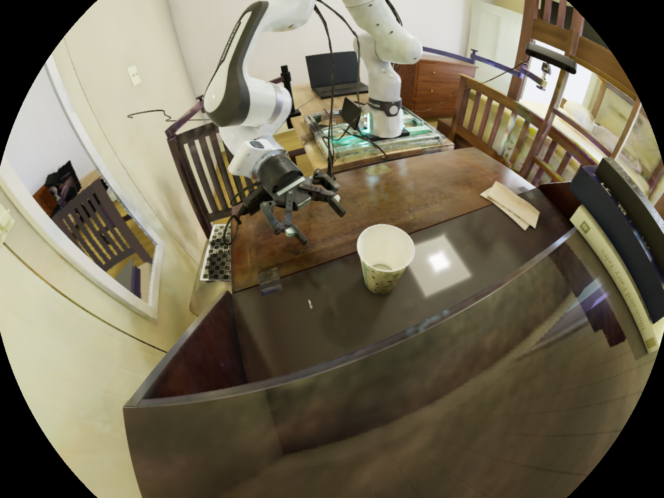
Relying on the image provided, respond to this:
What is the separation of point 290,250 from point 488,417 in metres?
0.465

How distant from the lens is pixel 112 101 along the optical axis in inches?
20.83

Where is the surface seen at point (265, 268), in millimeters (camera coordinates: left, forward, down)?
(140, 480, 41)

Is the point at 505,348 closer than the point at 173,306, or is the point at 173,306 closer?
the point at 505,348

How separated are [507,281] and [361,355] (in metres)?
0.124

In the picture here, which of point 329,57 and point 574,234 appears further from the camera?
point 329,57

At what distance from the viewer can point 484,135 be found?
1.225 meters

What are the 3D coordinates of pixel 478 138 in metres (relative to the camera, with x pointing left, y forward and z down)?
(-0.992, 1.260, -0.746)

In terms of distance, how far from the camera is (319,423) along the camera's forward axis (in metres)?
0.105

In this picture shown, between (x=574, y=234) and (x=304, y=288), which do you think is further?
(x=304, y=288)

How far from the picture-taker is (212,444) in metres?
0.095

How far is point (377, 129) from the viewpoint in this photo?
0.771m

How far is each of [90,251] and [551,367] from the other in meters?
0.887

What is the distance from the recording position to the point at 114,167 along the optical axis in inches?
22.89

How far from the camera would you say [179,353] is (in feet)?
0.635

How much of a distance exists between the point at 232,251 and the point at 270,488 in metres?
0.511

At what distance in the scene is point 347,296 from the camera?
42.4cm

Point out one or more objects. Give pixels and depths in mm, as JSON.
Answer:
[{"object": "brown folded paper", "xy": [529, 214], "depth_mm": 495}, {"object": "chair", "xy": [185, 173], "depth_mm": 789}, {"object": "white patterned coffee cup", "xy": [392, 256], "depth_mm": 415}, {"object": "thick dark blue book", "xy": [590, 193], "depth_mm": 139}]
